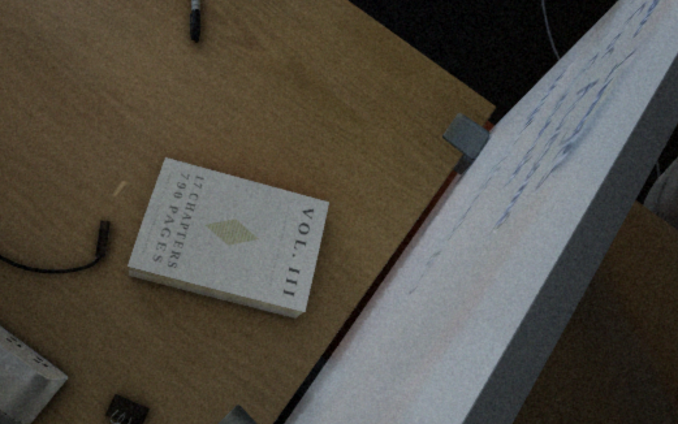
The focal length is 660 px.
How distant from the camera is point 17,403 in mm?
678

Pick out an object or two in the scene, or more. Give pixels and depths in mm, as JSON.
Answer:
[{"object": "black cable", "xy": [100, 250], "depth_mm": 801}]

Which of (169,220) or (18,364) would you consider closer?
(18,364)

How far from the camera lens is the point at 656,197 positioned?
127.5 centimetres

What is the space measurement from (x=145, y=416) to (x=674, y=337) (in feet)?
2.421

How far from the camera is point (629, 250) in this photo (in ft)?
3.263

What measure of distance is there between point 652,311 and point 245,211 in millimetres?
605

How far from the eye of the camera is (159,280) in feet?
2.617

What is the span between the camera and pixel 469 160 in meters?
0.968

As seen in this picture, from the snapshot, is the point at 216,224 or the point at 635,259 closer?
the point at 216,224

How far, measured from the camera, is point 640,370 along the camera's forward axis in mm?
933

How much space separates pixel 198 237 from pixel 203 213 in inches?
1.26

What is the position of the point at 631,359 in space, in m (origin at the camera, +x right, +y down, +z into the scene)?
(0.408, 0.207, 0.935)

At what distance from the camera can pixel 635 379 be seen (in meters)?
0.927

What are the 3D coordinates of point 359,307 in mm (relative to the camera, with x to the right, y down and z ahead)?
(34, 163, 1121)

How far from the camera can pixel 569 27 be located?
7.149ft

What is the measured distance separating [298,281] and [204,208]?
14.8 cm
